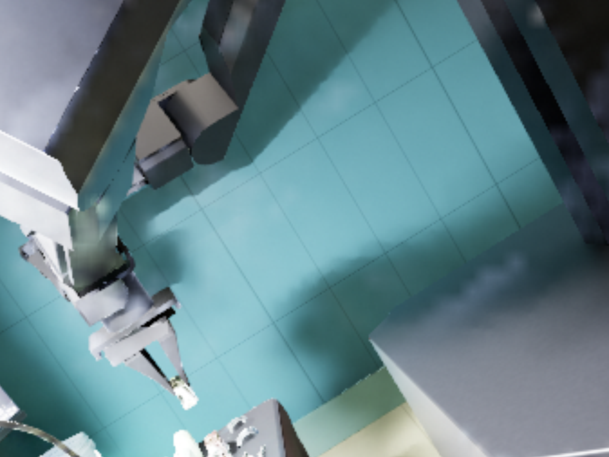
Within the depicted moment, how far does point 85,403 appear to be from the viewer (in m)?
1.222

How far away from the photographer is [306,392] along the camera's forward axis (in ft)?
4.128

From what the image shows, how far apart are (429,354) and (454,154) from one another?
63.8cm

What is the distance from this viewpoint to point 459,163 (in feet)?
4.179

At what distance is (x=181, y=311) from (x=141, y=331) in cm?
55.2

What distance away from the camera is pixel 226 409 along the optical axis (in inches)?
49.04

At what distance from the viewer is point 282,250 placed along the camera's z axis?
124.8 centimetres

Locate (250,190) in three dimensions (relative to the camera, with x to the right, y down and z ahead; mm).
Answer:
(-99, -66, 1240)

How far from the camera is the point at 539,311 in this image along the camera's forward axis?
0.656 metres

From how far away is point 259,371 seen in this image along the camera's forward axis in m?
1.249

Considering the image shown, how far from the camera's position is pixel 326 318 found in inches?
49.54

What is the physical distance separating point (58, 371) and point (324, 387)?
496 mm

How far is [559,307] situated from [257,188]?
0.706 metres

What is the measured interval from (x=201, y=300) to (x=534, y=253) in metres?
0.631

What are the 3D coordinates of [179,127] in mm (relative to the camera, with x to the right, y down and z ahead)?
(-194, -155, 1065)

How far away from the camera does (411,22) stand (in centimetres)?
125.9

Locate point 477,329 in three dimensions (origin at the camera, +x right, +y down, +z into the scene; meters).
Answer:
(0.187, 0.110, 0.705)
